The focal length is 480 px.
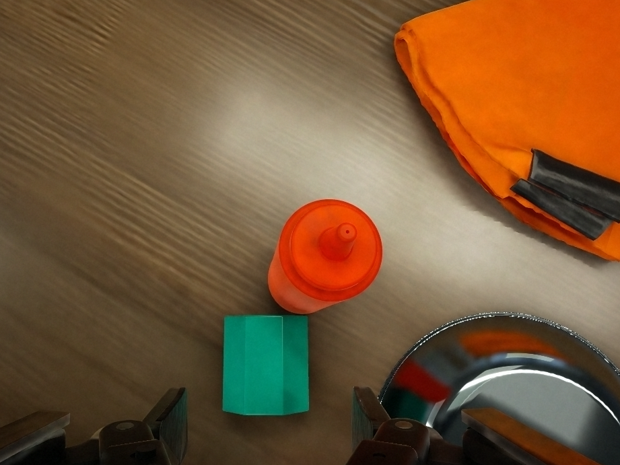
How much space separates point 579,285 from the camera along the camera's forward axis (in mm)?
251

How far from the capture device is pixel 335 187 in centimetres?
25.4

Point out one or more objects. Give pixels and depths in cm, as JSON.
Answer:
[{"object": "green block", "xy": [263, 354], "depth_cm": 19.9}, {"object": "red squeeze bottle", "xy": [340, 266], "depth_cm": 15.2}]

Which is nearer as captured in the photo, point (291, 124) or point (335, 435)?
point (335, 435)

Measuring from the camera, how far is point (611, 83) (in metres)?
0.253

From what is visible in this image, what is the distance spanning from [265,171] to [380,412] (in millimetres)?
150

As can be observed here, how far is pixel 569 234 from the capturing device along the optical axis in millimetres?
249

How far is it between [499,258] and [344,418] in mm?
112

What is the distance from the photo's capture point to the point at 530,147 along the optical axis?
24.0 centimetres

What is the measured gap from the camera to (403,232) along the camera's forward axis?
0.825ft

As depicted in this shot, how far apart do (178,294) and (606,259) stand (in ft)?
0.704

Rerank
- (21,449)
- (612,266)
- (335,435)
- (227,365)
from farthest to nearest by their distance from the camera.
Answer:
1. (612,266)
2. (335,435)
3. (227,365)
4. (21,449)

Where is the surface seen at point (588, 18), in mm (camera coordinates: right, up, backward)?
(145, 112, -261)

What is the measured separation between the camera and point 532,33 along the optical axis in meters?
0.256

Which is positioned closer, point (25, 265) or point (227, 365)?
point (227, 365)

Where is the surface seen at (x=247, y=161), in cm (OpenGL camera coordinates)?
(-3.3, 3.8, -25.5)

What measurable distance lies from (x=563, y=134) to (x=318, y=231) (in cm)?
16.0

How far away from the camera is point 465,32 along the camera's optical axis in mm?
253
